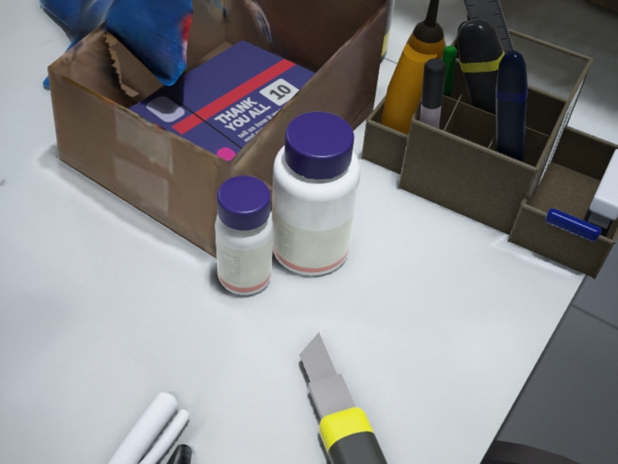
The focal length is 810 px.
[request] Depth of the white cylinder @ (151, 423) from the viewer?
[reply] 0.483 m.
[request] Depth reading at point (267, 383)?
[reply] 0.519 m.
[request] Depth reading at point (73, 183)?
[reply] 0.623 m.
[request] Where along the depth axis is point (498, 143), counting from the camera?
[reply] 0.564 m.
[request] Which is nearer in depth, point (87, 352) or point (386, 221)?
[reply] Point (87, 352).
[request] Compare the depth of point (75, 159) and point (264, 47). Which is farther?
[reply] Point (264, 47).
